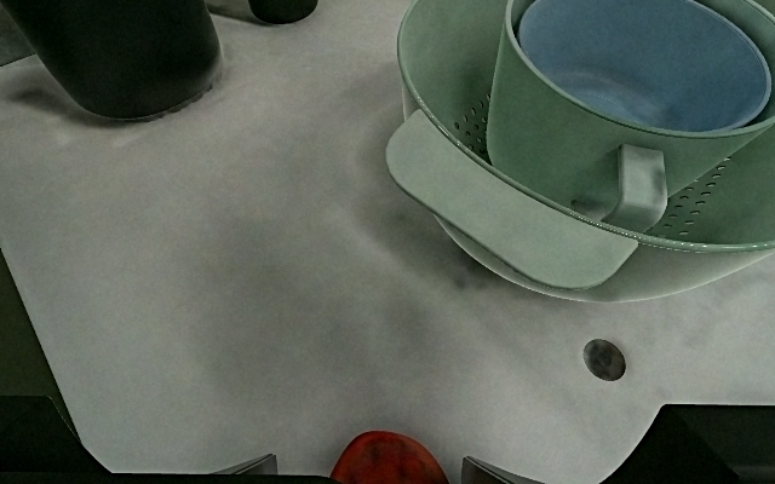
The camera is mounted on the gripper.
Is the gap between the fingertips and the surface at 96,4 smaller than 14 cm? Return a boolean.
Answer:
False
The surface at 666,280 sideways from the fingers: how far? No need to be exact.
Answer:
10 cm right
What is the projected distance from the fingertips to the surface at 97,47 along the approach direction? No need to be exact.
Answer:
14 cm
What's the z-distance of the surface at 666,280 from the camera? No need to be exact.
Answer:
13 cm
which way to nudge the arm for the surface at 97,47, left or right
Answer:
Left
